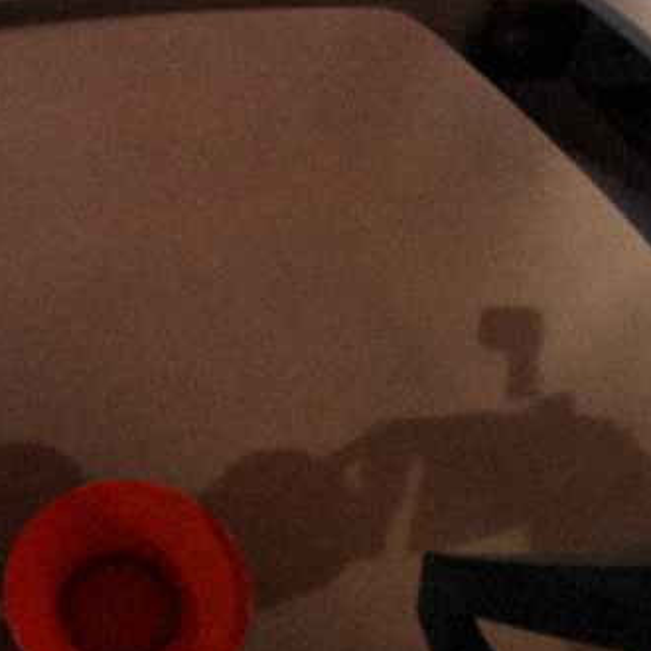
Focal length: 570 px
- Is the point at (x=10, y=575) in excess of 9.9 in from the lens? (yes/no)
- no
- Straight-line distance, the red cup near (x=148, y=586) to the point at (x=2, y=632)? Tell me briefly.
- Straight line: 2.7 in.
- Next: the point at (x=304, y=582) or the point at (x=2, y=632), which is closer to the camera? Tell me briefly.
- Going with the point at (x=2, y=632).
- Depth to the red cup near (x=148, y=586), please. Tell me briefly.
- 9.1 in or so.
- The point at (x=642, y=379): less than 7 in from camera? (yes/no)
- no
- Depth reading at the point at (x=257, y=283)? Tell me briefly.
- Depth: 13.6 in.
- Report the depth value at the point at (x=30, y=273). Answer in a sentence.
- I'd estimate 11.5 in.
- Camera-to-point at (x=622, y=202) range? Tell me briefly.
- 33.7 in, roughly.
